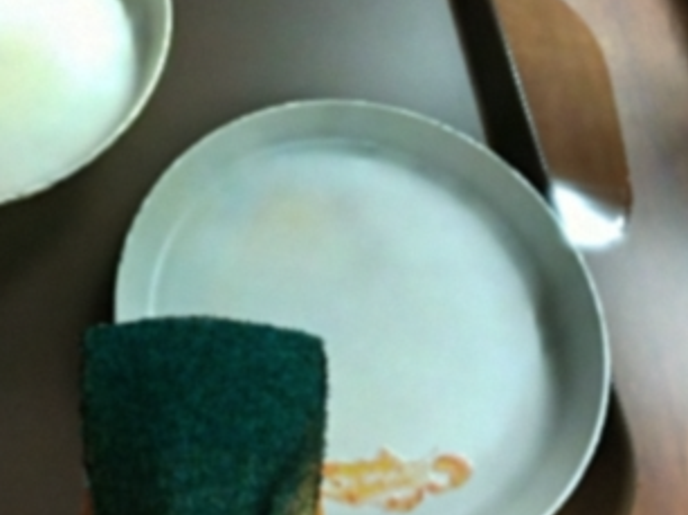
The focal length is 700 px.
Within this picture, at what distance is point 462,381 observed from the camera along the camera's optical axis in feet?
0.949

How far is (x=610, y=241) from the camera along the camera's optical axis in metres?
0.339

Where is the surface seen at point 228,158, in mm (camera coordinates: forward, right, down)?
(300, -52, -44)

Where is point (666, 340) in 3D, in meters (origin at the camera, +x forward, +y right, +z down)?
(0.325, 0.129, 0.032)

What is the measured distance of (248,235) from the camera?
0.294 m

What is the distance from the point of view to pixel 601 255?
0.335m

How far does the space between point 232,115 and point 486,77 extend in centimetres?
12.7

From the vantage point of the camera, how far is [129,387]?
0.143 m

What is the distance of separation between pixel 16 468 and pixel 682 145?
1.096 feet

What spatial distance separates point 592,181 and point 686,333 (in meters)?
0.076

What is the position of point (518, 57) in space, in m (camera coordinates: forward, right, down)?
(0.375, 0.087, -0.105)

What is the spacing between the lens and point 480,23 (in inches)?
14.24

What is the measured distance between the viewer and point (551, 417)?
0.289m

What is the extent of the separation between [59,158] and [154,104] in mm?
64

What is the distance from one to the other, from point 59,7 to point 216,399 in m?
0.224

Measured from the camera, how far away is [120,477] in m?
0.138

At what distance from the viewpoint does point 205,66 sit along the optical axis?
32.8 cm
